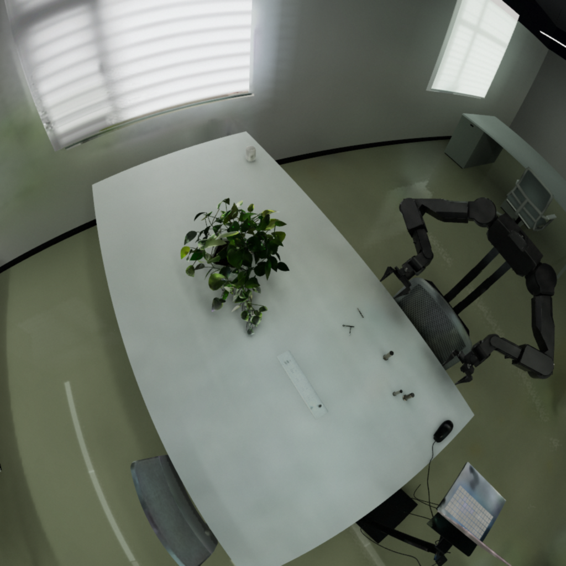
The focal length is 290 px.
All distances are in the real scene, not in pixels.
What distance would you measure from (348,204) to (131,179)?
1985 millimetres

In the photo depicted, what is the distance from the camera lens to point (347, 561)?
3.911 feet

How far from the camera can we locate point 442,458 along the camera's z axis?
5.166 ft

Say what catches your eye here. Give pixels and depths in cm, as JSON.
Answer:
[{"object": "laptop", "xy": [474, 517], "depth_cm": 66.5}, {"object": "green plant", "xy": [233, 255], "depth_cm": 104.5}]

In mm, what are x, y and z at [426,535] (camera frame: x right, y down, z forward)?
(996, 1745, 1269)

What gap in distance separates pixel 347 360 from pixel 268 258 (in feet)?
1.77

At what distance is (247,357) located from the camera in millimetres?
1147

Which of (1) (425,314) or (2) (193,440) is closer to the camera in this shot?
(2) (193,440)

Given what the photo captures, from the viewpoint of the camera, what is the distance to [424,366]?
1.18 m

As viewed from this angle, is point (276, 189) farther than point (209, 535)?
Yes

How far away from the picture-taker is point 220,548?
120.8cm

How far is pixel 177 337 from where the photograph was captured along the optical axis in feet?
3.81

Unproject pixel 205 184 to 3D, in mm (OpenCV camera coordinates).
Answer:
(-477, -606, 1659)

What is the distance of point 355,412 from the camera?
1059mm

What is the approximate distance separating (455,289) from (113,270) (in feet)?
6.16

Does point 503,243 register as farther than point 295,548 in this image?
Yes

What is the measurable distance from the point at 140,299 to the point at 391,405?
1.22 metres

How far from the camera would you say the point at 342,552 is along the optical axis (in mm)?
1232
